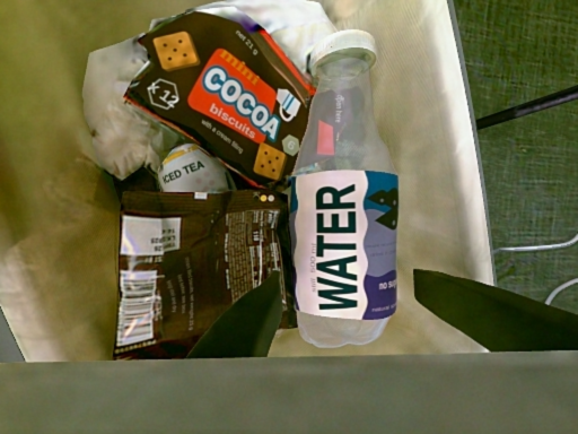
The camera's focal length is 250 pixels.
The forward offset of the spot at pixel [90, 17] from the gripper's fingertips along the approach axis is 4.8 centimeters.
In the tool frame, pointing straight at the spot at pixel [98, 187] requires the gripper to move up.
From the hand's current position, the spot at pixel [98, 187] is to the left.
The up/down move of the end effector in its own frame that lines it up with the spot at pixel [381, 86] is 11.9 centimeters up.
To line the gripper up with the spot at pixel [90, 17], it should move 17.4 centimeters left and 17.4 centimeters up.
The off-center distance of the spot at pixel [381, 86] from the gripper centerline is 2.9 centimeters right.
